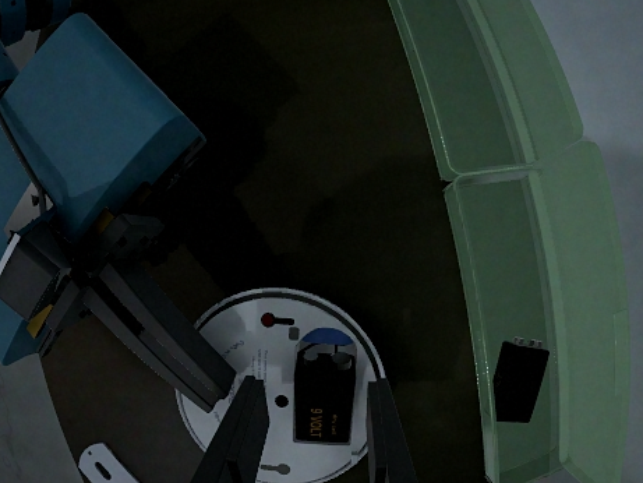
depth from camera for the green plastic box at (532,229)
(in centimeters) Answer: 17.9
In terms of depth, which comes first from the camera: the surface at (38,282) or the black battery at (314,402)? Answer: surface at (38,282)
Find which of the surface at (219,436) and the surface at (209,313) lies farther from the camera. Answer: surface at (209,313)
Say the depth of the surface at (109,80). (in centimeters) Answer: 10.6
I need the depth offset of the surface at (112,62) relative to the surface at (239,471), please. (in centimeters) Answer: 2.5
What depth does the camera see the surface at (260,426) at? (in centimeters) Answer: 10.8
how far away is the green plastic box at (532,229) from the surface at (239,471)
(in centimeters) Answer: 19.1
Work out how far the surface at (219,436) is from the surface at (38,282). (in centimeters) Answer: 7.2
